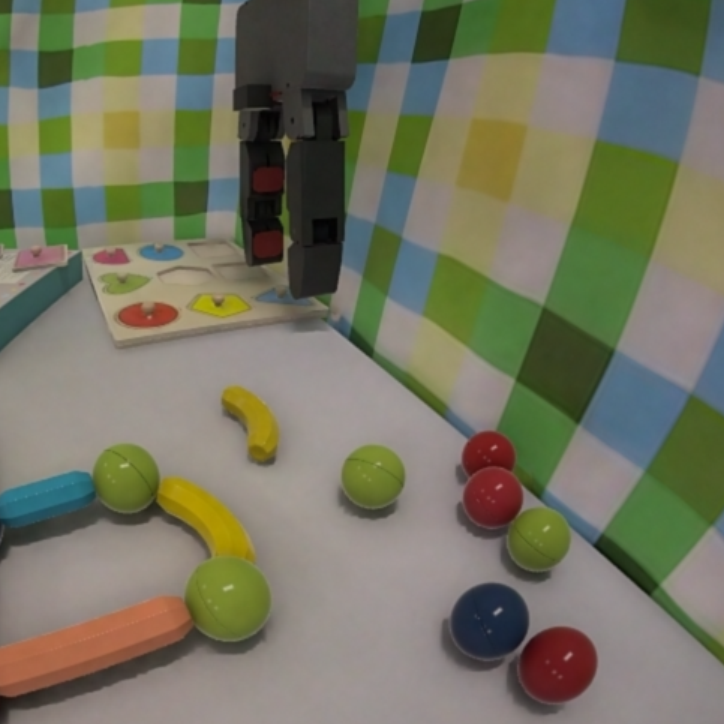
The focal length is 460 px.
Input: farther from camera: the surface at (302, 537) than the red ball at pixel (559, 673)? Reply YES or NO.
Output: YES
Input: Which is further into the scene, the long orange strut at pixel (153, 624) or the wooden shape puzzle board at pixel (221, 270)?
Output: The wooden shape puzzle board
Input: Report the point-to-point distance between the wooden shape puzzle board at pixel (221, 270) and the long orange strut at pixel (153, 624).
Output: Approx. 466 mm
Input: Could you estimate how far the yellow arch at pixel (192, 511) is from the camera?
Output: Approx. 196 mm
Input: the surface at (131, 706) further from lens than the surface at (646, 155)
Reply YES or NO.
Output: NO
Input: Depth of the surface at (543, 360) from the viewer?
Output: Approx. 266 mm
